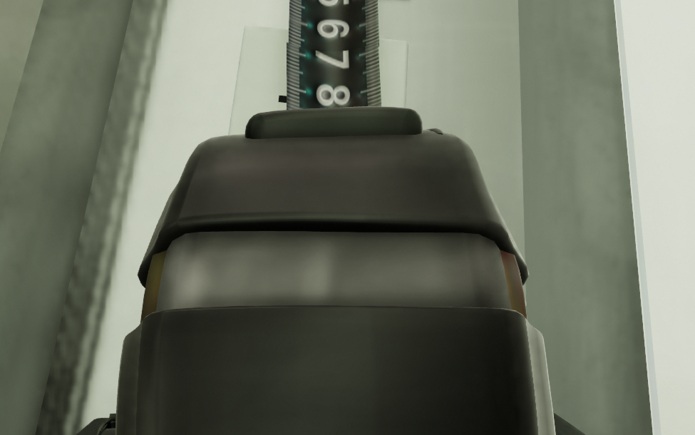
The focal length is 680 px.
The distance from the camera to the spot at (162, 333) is 64 millimeters.
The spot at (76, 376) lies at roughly 161 millimeters from the camera.
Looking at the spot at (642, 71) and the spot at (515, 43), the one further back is the spot at (515, 43).
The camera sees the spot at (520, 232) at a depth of 183 millimeters.
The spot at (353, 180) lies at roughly 75 millimeters from the camera.
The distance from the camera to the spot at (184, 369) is 62 millimeters.
